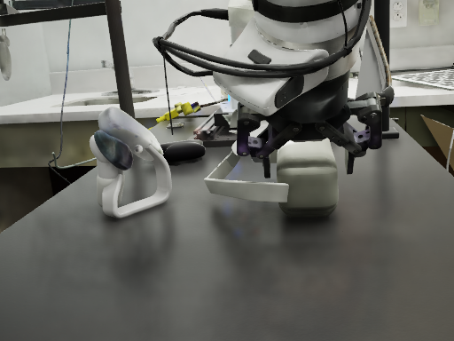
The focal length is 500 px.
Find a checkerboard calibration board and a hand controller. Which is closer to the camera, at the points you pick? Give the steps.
Checkerboard calibration board: pixel (430, 77), depth: about 160.0 cm
Hand controller: pixel (111, 152), depth: about 61.6 cm
Depths: 61.6 < 160.0
Closer to the camera: hand controller
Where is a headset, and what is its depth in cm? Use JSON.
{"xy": [309, 187], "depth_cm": 54.7}
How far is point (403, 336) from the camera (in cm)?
34.8
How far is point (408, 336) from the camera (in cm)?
34.8
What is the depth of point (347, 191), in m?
0.67
